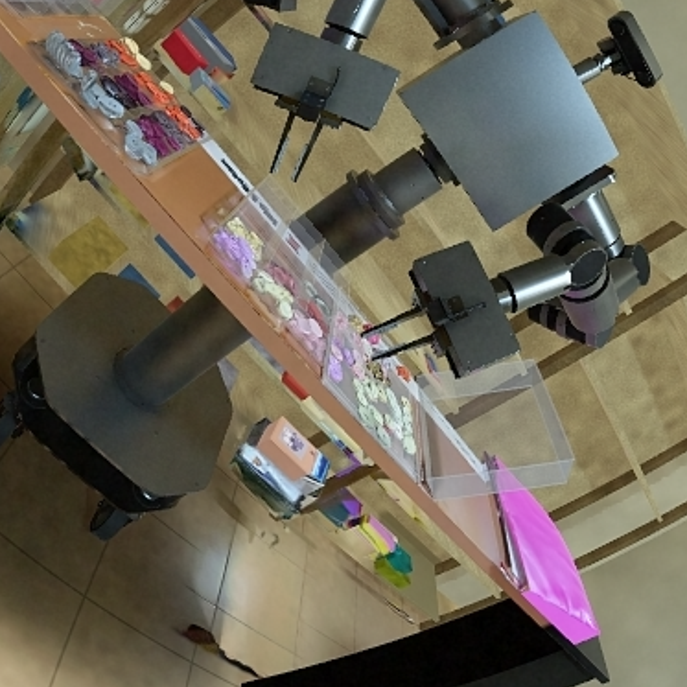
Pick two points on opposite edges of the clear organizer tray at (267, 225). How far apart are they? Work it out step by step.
Real size: about 19.2 cm
Opposite edges: (237, 205), (345, 326)
Size in pixels = sqrt((345 - 237)^2 + (326 - 205)^2) = 162 px
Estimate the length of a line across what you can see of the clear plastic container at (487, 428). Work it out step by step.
Real size: about 19.7 cm
Opposite edges: (423, 438), (559, 419)
Size in pixels = sqrt((559 - 423)^2 + (438 - 419)^2) = 137 px
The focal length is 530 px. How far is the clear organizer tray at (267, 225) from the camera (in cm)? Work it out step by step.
Distance = focal length * real size / size in pixels = 530 * 19.2 / 162 = 62.8 cm
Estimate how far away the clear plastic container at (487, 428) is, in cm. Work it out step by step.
Distance = focal length * real size / size in pixels = 530 * 19.7 / 137 = 76.2 cm
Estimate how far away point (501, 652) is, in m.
1.024
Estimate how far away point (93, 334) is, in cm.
117.1
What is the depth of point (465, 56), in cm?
78.8
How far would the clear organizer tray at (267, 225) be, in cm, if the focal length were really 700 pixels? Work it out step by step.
Distance = focal length * real size / size in pixels = 700 * 19.2 / 162 = 83.0 cm
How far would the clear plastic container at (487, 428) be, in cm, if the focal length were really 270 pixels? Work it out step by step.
Distance = focal length * real size / size in pixels = 270 * 19.7 / 137 = 38.8 cm
